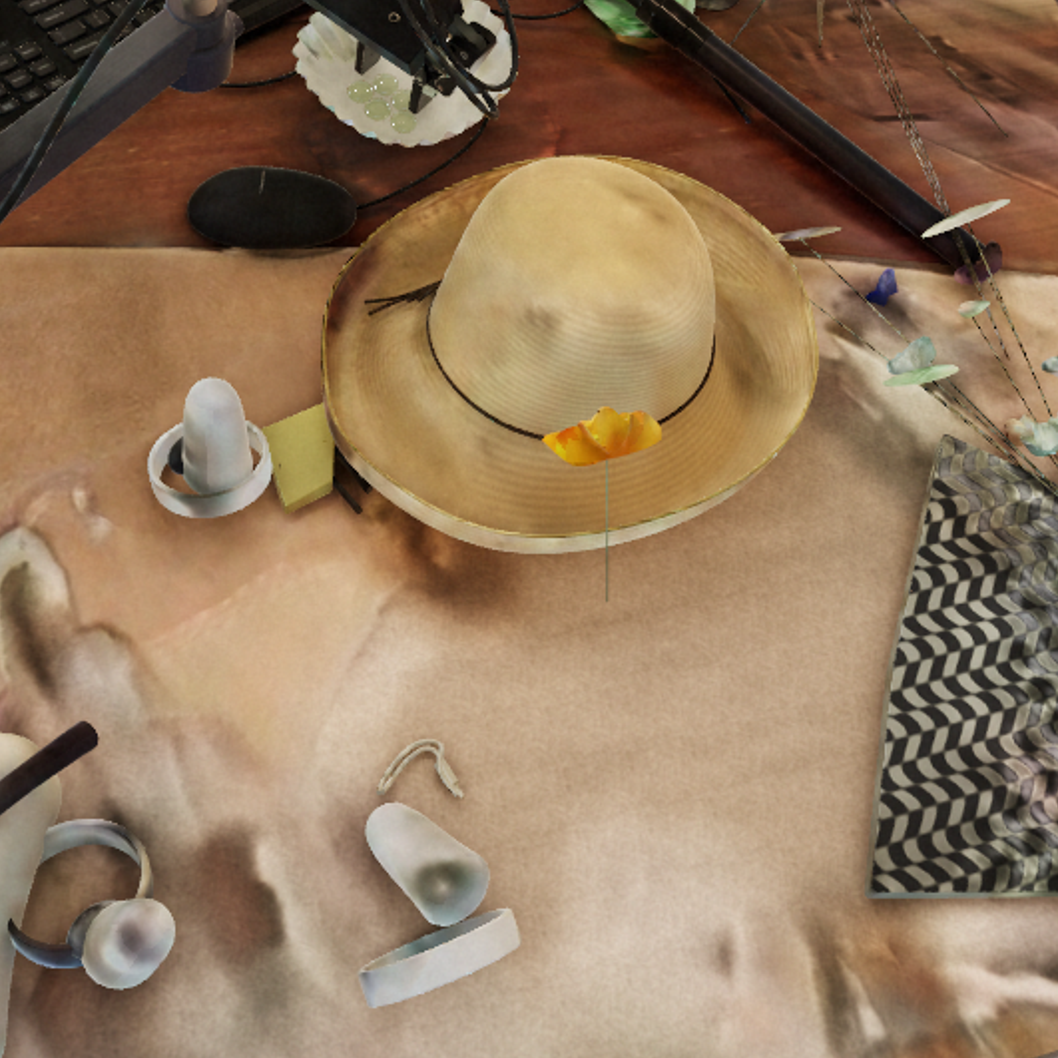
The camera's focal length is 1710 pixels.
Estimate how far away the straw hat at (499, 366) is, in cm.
111.5
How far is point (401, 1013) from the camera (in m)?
0.91
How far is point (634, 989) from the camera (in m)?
0.94
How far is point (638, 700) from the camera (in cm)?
102.6
